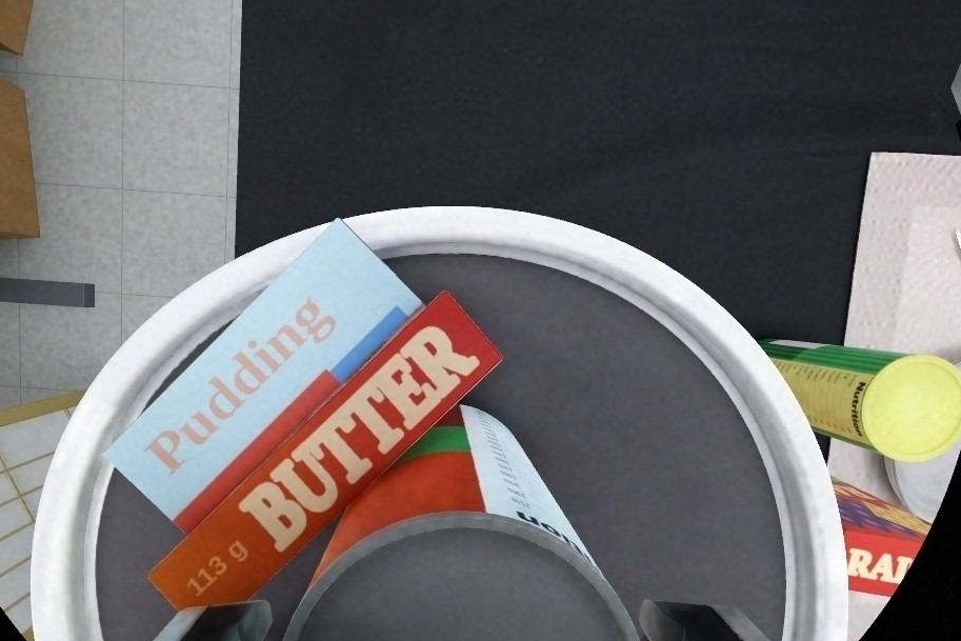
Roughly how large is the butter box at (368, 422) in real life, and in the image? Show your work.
Real size: about 10.0 cm
Endpoints: (174, 607), (474, 323)
Size in pixels = sqrt((474 - 174)^2 + (607 - 323)^2) = 413 px
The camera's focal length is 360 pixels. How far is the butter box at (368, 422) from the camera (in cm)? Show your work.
Depth = focal length * real size / size in pixels = 360 * 10.0 / 413 = 8.7 cm
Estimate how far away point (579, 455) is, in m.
0.141
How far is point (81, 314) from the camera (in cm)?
108.9
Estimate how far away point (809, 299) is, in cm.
30.8
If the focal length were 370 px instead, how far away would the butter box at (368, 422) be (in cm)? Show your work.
Depth = focal length * real size / size in pixels = 370 * 10.0 / 413 = 9.0 cm
